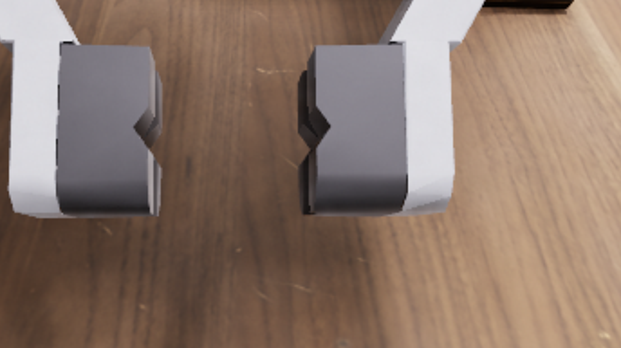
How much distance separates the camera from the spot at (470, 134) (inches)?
13.9 inches
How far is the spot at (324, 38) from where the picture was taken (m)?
0.404 metres
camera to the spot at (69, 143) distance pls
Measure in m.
0.073 metres
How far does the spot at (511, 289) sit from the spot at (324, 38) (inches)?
7.2 inches
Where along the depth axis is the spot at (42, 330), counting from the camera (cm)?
25.1 centimetres
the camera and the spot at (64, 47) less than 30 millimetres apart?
No
